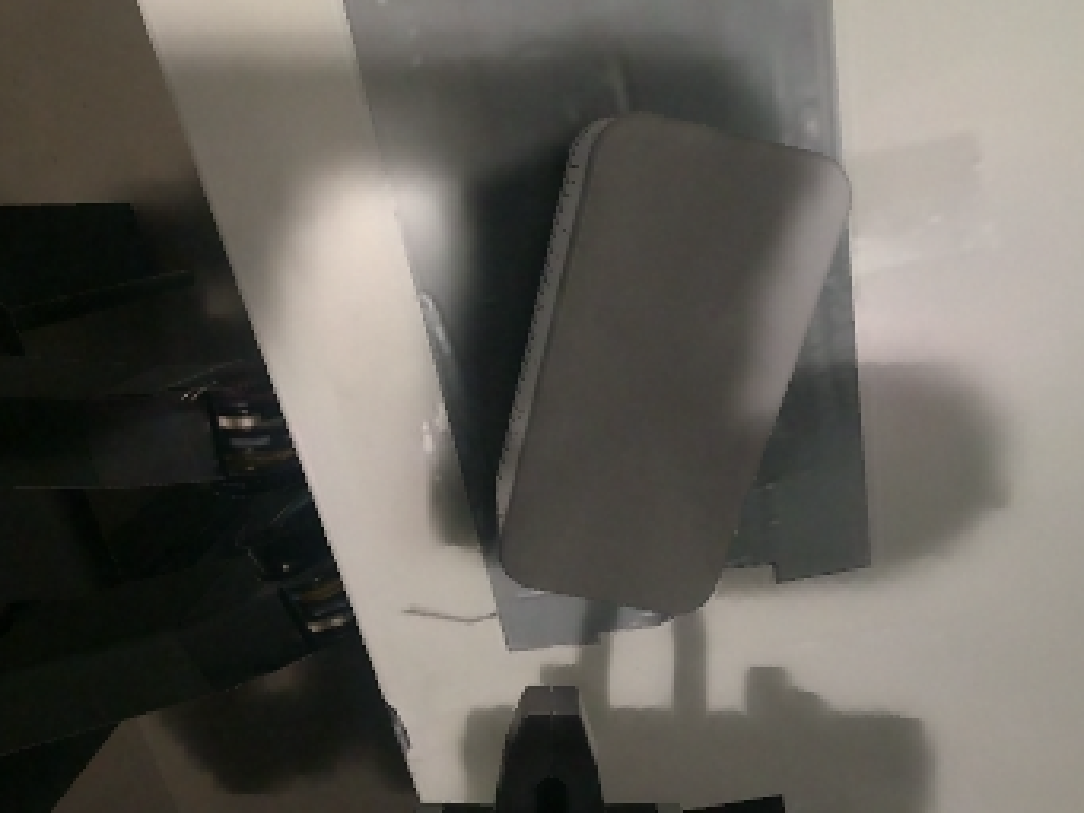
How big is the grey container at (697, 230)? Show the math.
True size ~ 15.9 cm
Opposite edges: (612, 602), (721, 130)
Apparent size = sqrt((721 - 612)**2 + (602 - 130)**2) = 484 px
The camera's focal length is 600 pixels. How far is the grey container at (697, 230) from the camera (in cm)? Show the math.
Distance = focal length * true size / apparent size = 600 * 15.9 / 484 = 19.7 cm
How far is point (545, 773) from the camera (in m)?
0.102
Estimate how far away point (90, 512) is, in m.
0.678
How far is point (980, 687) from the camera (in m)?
0.298
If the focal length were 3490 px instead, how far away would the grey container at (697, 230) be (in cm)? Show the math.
Distance = focal length * true size / apparent size = 3490 * 15.9 / 484 = 114.7 cm
